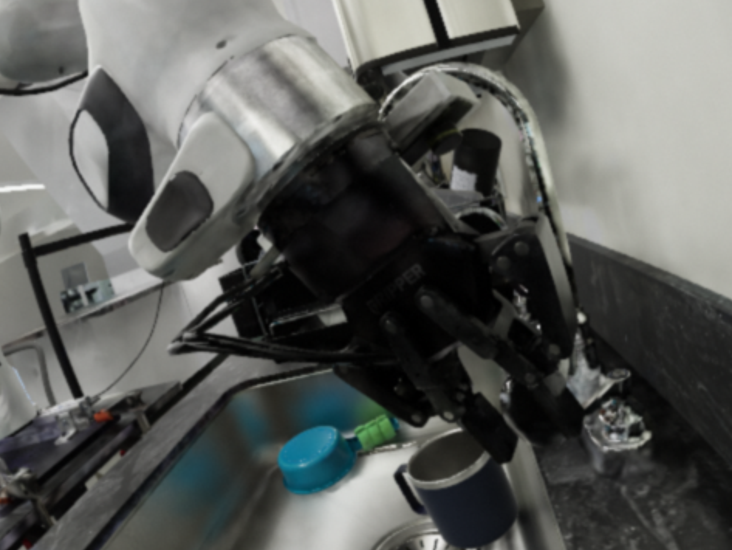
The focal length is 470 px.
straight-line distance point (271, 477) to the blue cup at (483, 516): 38.3 cm
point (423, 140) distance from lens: 26.3 cm
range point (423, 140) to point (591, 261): 28.4 cm
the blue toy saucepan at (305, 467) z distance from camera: 59.3 cm
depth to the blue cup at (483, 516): 39.5 cm
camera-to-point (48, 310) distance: 83.6 cm
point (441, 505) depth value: 40.0 cm
